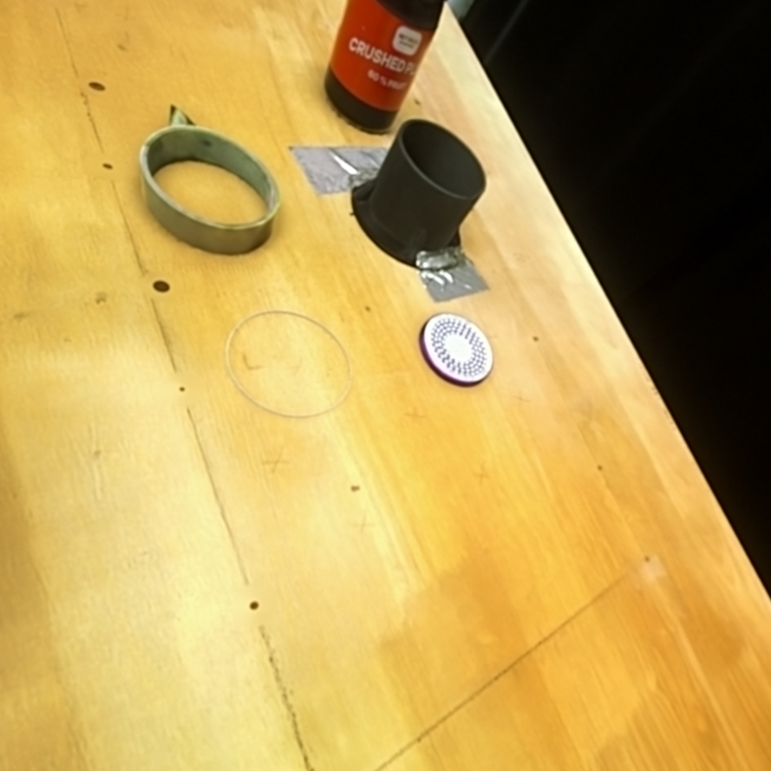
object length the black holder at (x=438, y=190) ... 0.115 m
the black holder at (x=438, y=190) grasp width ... 0.076 m
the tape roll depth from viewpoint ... 0.309 m
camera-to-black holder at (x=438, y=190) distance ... 0.354 m
